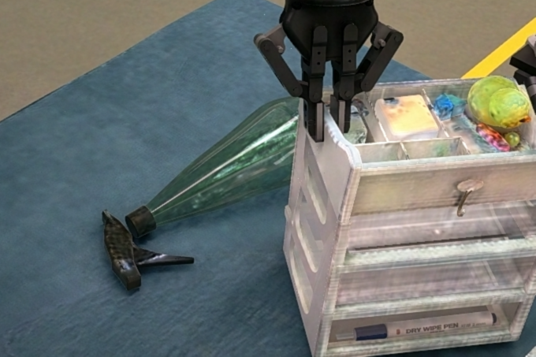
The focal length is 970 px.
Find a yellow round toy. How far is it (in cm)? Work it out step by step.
Location: (510, 105)
Edge pixels: (467, 102), (528, 102)
Span in the image = 528 − 467 = 61 px
Real span ≈ 5.9 cm
Depth = focal length × real span / span in the image = 970 × 5.9 / 61 = 93.8 cm
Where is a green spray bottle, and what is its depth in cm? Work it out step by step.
Location: (265, 136)
Edge pixels: (214, 144), (256, 196)
Span in the image = √((256 − 214)² + (196 − 144)²) = 67 px
Real span ≈ 7.5 cm
Depth = focal length × real span / span in the image = 970 × 7.5 / 67 = 108.6 cm
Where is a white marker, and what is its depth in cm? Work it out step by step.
Location: (368, 337)
Edge pixels: (356, 339), (445, 328)
Span in the image = √((445 − 356)² + (339 − 328)²) = 90 px
Real span ≈ 9.1 cm
Depth = focal length × real span / span in the image = 970 × 9.1 / 90 = 98.1 cm
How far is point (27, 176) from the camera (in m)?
1.128
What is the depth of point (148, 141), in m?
1.192
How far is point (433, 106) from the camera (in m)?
0.935
